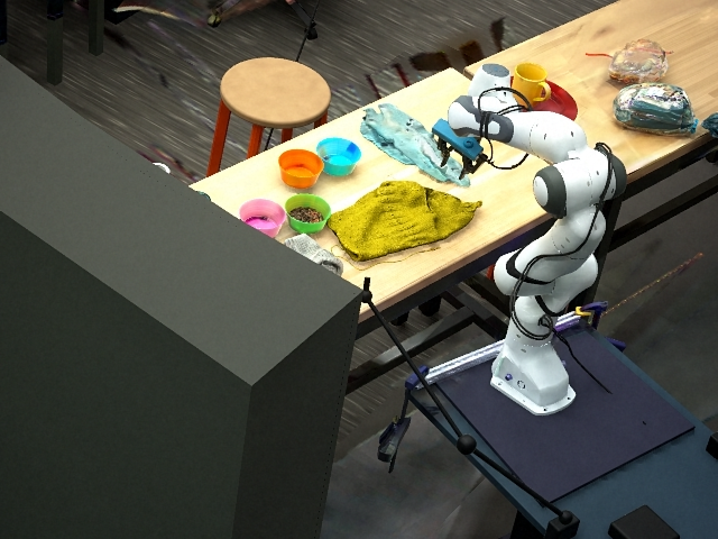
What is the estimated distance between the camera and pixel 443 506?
208.52 inches

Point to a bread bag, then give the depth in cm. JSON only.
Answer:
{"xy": [670, 107], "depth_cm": 511.5}

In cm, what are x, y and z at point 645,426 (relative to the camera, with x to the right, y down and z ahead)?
(70.4, 38.4, 456.1)

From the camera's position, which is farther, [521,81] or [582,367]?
[521,81]

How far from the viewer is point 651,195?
6.534 metres

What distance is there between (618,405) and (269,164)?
109.0 cm

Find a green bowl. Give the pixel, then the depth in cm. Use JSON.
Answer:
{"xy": [300, 226], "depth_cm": 460.2}

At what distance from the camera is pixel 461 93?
5196 millimetres

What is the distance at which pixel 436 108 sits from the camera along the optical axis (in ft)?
16.815

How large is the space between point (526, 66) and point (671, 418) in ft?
3.742

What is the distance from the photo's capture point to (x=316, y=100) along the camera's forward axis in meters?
5.586

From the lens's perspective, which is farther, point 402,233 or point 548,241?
point 402,233

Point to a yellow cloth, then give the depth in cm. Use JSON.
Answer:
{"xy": [405, 224], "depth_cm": 470.0}

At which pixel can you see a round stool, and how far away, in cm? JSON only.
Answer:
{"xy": [263, 82], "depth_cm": 561.9}

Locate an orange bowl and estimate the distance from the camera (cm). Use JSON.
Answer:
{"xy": [295, 176], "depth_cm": 472.0}

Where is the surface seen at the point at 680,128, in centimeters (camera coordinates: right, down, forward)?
(89.4, -39.2, 516.9)

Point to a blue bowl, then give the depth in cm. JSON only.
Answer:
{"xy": [336, 154], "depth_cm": 488.7}

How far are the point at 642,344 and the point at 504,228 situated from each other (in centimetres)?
133.1

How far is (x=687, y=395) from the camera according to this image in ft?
18.968

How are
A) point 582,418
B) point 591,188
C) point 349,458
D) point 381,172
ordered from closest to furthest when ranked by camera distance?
point 591,188 → point 582,418 → point 381,172 → point 349,458

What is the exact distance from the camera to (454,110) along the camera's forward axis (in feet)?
14.549

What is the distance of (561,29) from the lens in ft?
18.106

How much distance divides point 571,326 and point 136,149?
209.2cm
